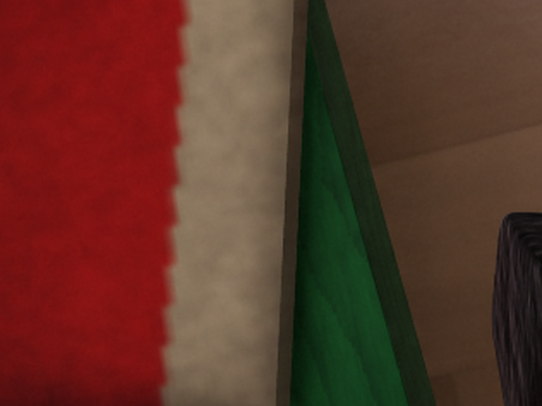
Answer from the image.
Give the depth of point column 240, row 153 relative to the camera.
A. 6.9cm B. 12.9cm C. 3.7cm D. 24.2cm
Answer:
B. 12.9cm
What's the range from the camera to point column 36, row 228?
A. 1.4cm B. 6.4cm C. 3.0cm D. 13.6cm
Answer:
D. 13.6cm
Point column 36, row 144 vs point column 391, row 55, which is nearer the lens?
A. point column 36, row 144 B. point column 391, row 55
Answer:
A. point column 36, row 144
depth from camera for point column 503, row 89
A. 33.0cm B. 22.8cm C. 10.8cm D. 15.7cm
Answer:
B. 22.8cm
Check whether point column 194, row 393 lies at a greater depth than point column 403, row 0.
A. Yes B. No
Answer:
B. No
From point column 391, row 55, how far is point column 240, row 153?
A. 15.8cm B. 11.1cm
Answer:
B. 11.1cm
